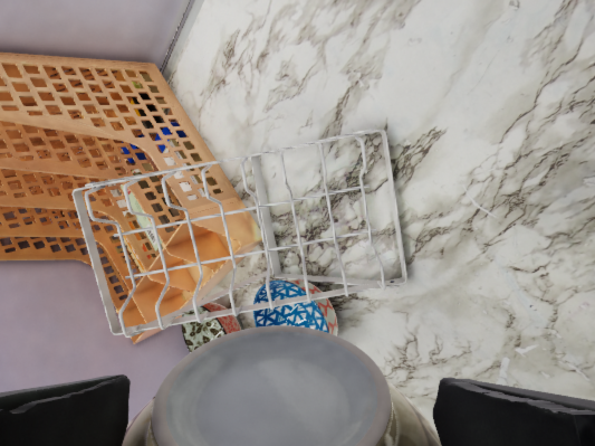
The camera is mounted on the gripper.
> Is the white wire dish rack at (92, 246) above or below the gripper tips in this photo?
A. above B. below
A. above
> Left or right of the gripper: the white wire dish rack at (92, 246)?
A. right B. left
B. left
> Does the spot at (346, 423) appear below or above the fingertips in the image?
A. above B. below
B. below
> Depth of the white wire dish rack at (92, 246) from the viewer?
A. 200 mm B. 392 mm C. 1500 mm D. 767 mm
B. 392 mm
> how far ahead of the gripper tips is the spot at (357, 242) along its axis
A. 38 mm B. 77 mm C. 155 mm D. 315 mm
D. 315 mm
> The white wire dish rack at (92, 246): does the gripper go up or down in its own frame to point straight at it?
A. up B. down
B. down
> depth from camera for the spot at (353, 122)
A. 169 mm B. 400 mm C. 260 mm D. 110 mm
B. 400 mm
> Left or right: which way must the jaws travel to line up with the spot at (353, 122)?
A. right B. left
A. right
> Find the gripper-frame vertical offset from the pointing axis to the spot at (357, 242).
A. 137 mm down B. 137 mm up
A. 137 mm down
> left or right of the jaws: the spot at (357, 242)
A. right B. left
A. right
